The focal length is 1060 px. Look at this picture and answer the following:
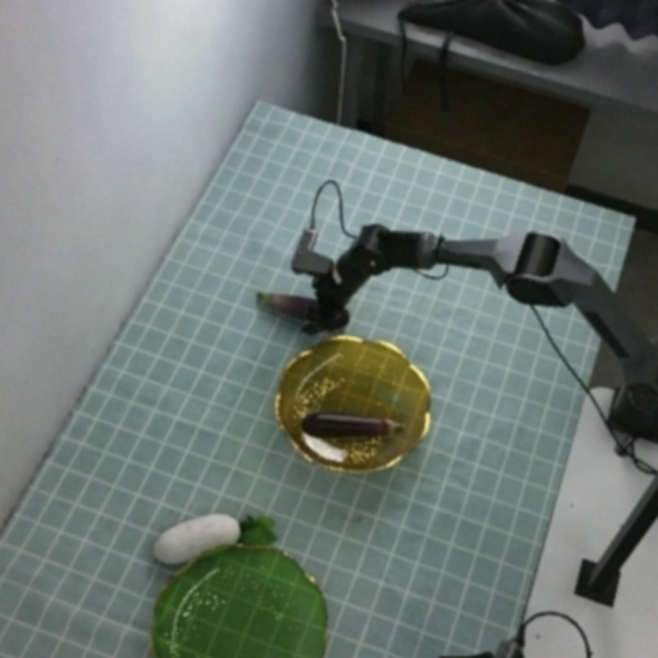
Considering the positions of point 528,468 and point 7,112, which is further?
point 528,468

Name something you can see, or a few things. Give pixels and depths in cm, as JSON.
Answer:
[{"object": "white radish", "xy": [200, 540], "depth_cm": 154.9}, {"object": "amber yellow plate", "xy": [351, 382], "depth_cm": 175.6}, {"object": "black bag", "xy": [520, 10], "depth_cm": 219.6}, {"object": "purple eggplant", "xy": [338, 423], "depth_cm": 167.0}, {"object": "green plate", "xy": [234, 649], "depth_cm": 150.7}]

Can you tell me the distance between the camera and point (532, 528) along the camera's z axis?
162.7 centimetres

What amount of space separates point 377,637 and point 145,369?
22.83 inches

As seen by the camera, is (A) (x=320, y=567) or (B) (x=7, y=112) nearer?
(B) (x=7, y=112)

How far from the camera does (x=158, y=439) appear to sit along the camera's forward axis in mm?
1689

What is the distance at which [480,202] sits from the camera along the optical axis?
6.519 ft

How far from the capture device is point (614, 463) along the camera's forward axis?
1.696m

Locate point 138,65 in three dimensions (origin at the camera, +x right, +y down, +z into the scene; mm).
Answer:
(-276, -383, 1552)

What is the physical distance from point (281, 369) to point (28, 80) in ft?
2.222

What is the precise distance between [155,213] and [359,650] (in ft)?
2.597

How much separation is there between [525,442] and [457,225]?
456 millimetres

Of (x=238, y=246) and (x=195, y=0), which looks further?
(x=238, y=246)

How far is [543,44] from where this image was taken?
2196 mm

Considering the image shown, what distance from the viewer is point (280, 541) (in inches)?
63.08

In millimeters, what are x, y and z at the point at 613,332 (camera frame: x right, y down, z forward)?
(415, 5, 1543)

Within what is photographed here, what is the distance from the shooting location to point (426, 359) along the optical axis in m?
1.790

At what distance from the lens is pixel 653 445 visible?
1.716m
